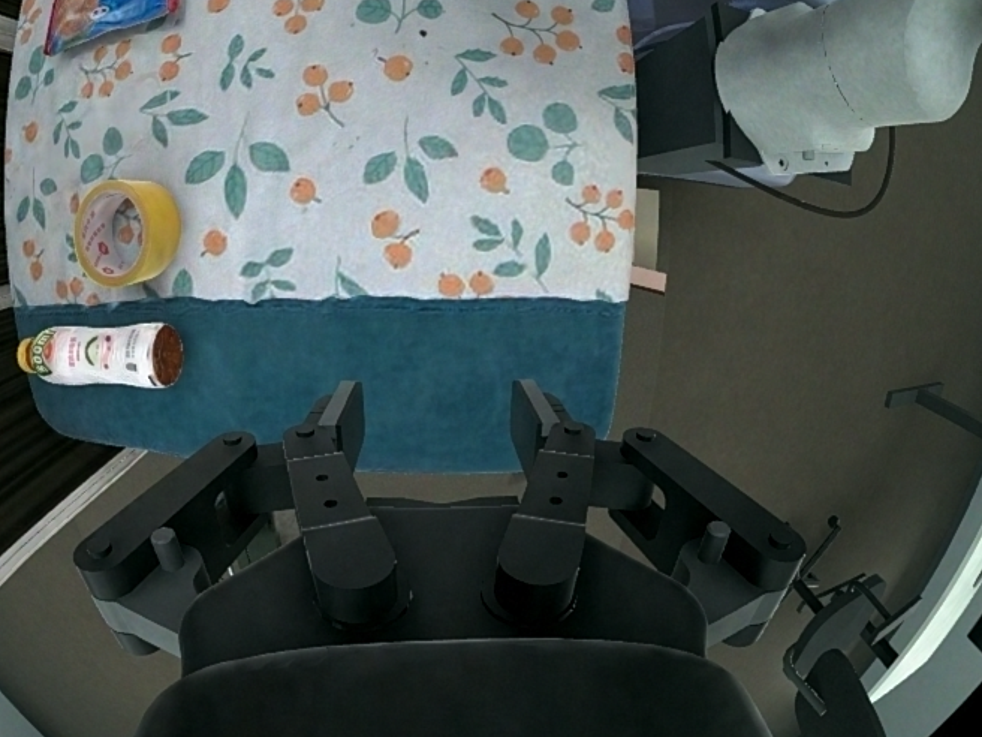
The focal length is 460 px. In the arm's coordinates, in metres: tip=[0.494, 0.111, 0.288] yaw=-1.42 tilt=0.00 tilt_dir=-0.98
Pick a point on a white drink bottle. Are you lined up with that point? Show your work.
White drink bottle: pixel (114, 354)
Spot straight below the gripper: (432, 290)
Offset right in the picture ~ -0.294 m
Offset up in the picture ~ -0.042 m
Picture right, in the arm's axes = (cos(yaw), sin(yaw)) = (cos(-1.42), sin(-1.42)) = (0.150, -0.989)
Picture up, in the arm's axes = (-sin(yaw), cos(yaw)) = (0.989, 0.150)
Move = offset right * picture right + offset up * picture up = -0.294 * (0.150, -0.989) + (-0.042) * (0.989, 0.150) = (-0.086, 0.284) m
New position = tip + move = (0.494, 0.111) + (-0.086, 0.284) = (0.408, 0.395) m
Distance to move = sqrt((-0.086)**2 + 0.284**2) = 0.297 m
Lined up (within 0.02 m)? 0.297 >= 0.02, so no
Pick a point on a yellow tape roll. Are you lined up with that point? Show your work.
Yellow tape roll: pixel (160, 250)
Spot straight below the gripper: (432, 290)
Offset right in the picture ~ -0.242 m
Offset up in the picture ~ 0.047 m
Picture right, in the arm's axes = (cos(yaw), sin(yaw)) = (cos(-1.42), sin(-1.42)) = (0.150, -0.989)
Picture up, in the arm's axes = (-sin(yaw), cos(yaw)) = (0.989, 0.150)
Move = offset right * picture right + offset up * picture up = -0.242 * (0.150, -0.989) + 0.047 * (0.989, 0.150) = (0.010, 0.246) m
New position = tip + move = (0.494, 0.111) + (0.010, 0.246) = (0.504, 0.357) m
Distance to move = sqrt(0.010**2 + 0.246**2) = 0.246 m
Lined up (within 0.02 m)? 0.246 >= 0.02, so no
